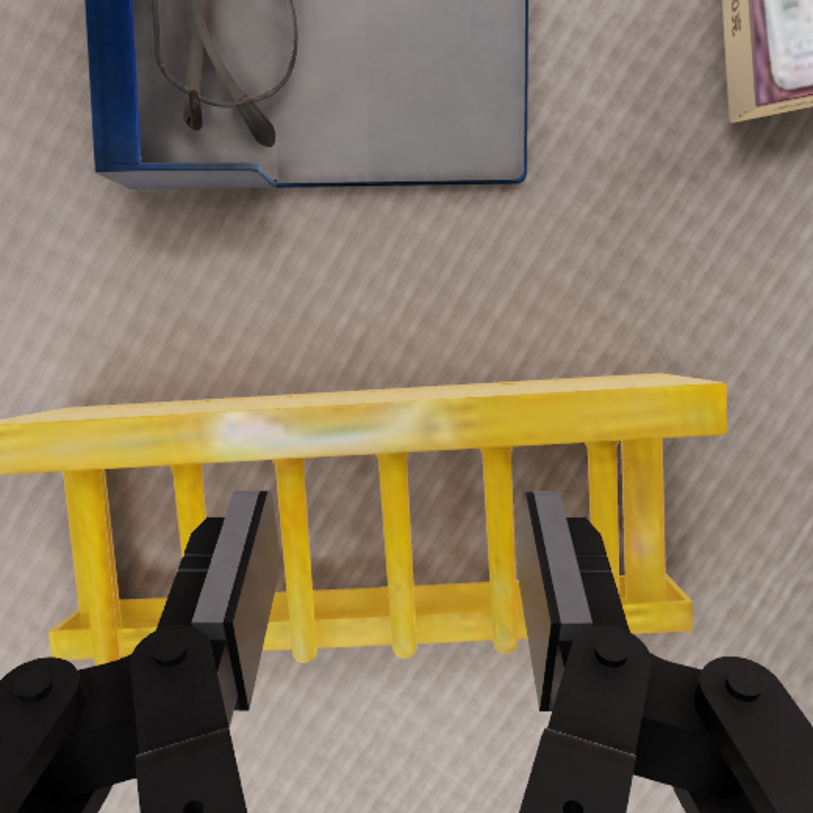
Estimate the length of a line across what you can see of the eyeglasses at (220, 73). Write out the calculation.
Real size ≈ 4.3 cm
Opposite edges: (162, 73), (292, 73)
Size in pixels = 292 - 162 = 130 px
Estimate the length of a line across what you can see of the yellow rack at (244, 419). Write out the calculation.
Real size ≈ 8.7 cm
Opposite edges: (341, 391), (356, 647)
Size in pixels = √((356 - 341)² + (647 - 391)²) = 256 px
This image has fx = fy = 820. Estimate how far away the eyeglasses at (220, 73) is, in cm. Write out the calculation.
Distance from the camera = focal length × real size / size in pixels = 820 × 4.3 / 130 = 27.1 cm
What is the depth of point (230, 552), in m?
0.144
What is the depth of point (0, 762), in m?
0.109
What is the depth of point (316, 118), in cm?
28.3
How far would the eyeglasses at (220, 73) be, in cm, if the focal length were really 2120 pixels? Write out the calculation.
Distance from the camera = focal length × real size / size in pixels = 2120 × 4.3 / 130 = 70.1 cm
